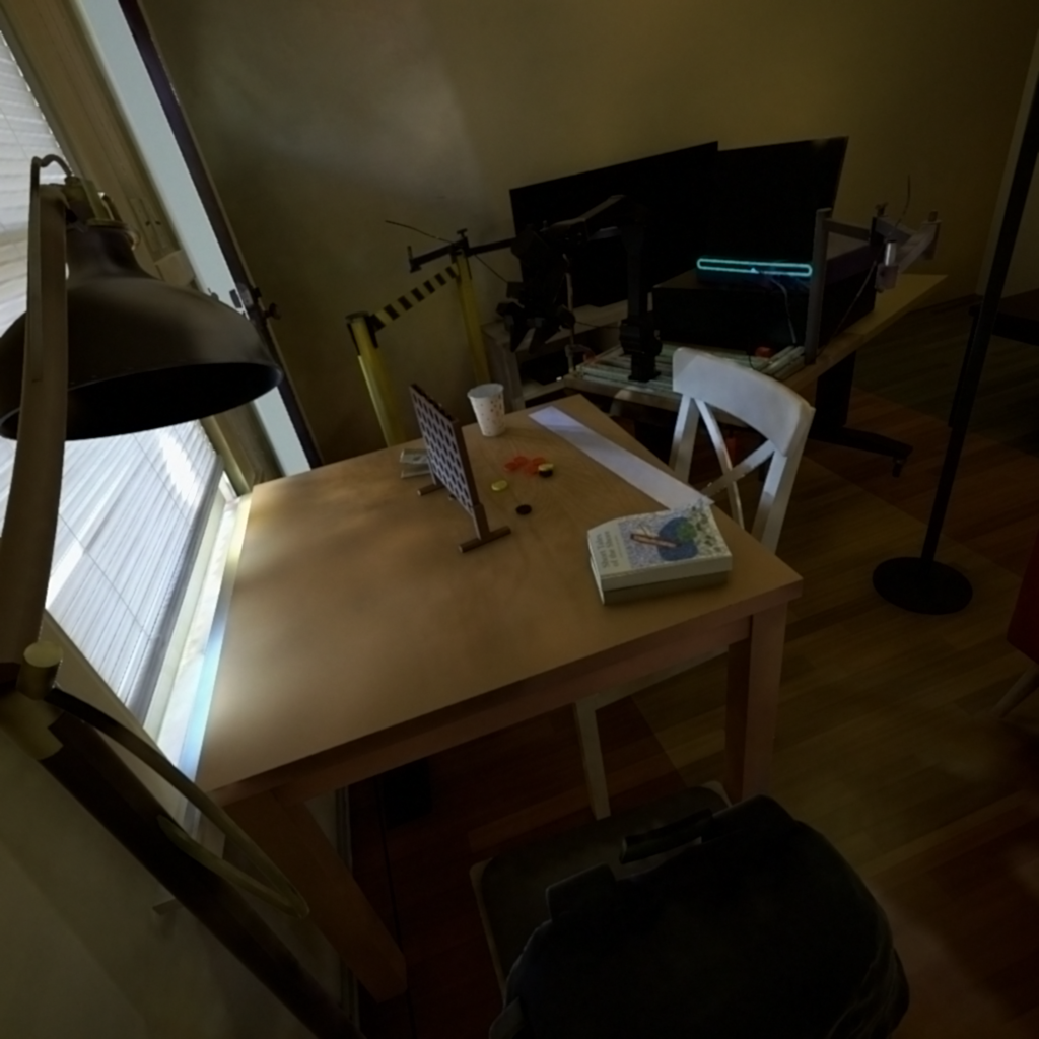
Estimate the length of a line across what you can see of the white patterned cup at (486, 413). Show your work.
Physical span: about 13.1 cm
Edge pixels: (485, 384), (488, 436)
Span in the image = sqrt((488 - 485)^2 + (436 - 384)^2) = 52 px
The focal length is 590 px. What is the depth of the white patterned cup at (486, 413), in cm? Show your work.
Distance from the camera = focal length * physical span / span in the image = 590 * 13.1 / 52 = 148.6 cm
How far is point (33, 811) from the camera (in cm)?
55.5
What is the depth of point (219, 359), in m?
0.426
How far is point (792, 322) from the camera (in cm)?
148.8
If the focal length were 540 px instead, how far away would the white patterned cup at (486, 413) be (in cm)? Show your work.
Distance from the camera = focal length * physical span / span in the image = 540 * 13.1 / 52 = 136.0 cm
